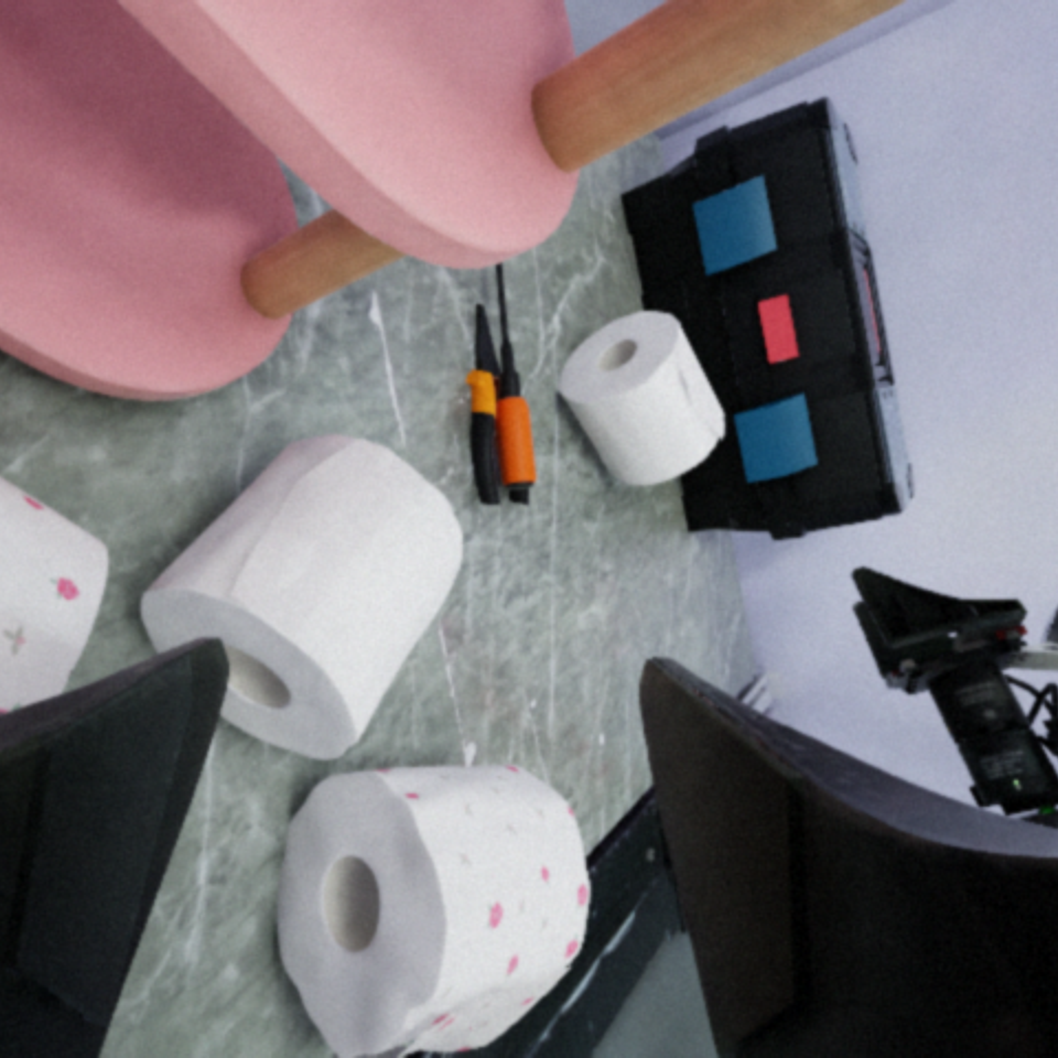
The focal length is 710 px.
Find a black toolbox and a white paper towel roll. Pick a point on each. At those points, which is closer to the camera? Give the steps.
Black toolbox: pixel (750, 285), depth ≈ 70.1 cm
White paper towel roll: pixel (474, 929), depth ≈ 28.7 cm
Compare the depths: 28.7 < 70.1
Answer: white paper towel roll
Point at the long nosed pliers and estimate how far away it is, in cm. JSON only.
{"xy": [483, 415], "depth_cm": 50.0}
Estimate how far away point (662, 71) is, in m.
0.20
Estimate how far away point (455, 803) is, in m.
0.31
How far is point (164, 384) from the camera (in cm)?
29.5
